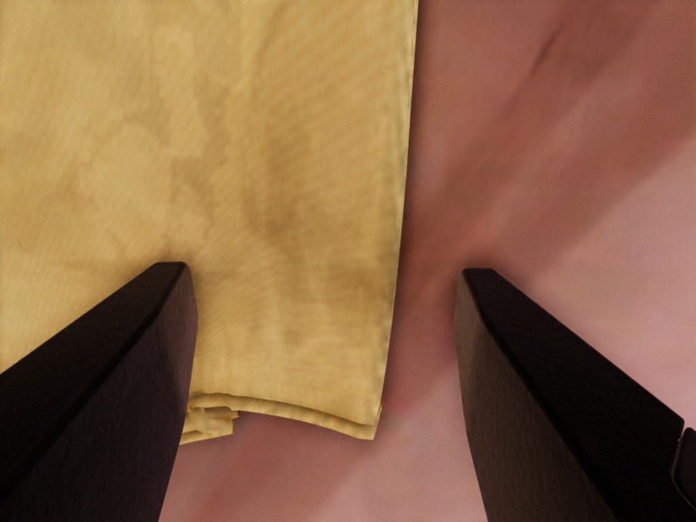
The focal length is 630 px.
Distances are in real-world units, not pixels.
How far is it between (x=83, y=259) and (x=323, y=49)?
0.045 meters

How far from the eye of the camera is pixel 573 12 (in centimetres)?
6.9

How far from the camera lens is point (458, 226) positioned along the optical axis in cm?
8.6

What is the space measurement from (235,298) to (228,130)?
0.026m

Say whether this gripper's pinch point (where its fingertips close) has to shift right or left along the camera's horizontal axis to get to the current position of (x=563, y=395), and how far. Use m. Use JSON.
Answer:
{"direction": "right", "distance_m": 0.021}

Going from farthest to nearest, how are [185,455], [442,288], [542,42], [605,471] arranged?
1. [185,455]
2. [442,288]
3. [542,42]
4. [605,471]

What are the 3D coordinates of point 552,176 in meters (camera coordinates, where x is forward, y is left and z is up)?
(0.081, -0.026, 0.011)

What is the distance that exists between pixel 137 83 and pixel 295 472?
0.077 m

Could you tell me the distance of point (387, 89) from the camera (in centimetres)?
6.7

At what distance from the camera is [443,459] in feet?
0.377

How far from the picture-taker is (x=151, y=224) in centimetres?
8.3

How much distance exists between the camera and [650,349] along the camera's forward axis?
0.321 feet

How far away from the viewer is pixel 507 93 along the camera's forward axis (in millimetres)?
75

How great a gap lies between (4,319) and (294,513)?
6.6 centimetres

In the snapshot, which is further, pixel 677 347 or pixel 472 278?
pixel 677 347

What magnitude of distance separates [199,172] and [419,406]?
0.055 meters

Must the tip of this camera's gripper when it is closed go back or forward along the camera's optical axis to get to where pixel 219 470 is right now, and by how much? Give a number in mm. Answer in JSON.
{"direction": "forward", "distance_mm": 34}

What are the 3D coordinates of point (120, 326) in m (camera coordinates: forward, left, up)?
(0.065, 0.023, -0.007)

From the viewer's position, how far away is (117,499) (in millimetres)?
61

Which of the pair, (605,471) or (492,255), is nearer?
(605,471)

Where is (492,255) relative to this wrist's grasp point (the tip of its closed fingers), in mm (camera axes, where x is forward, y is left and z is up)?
(4, -23, 6)

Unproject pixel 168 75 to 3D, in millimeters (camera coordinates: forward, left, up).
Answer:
(69, 20, 20)

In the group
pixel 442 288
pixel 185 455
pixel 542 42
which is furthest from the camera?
pixel 185 455

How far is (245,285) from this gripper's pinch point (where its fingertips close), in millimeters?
12

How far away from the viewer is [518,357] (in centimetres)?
6.0

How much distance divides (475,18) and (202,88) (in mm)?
31
